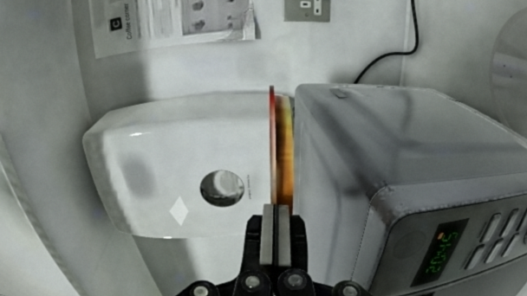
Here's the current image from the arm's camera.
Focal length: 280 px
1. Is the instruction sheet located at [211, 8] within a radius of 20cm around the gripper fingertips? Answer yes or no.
no
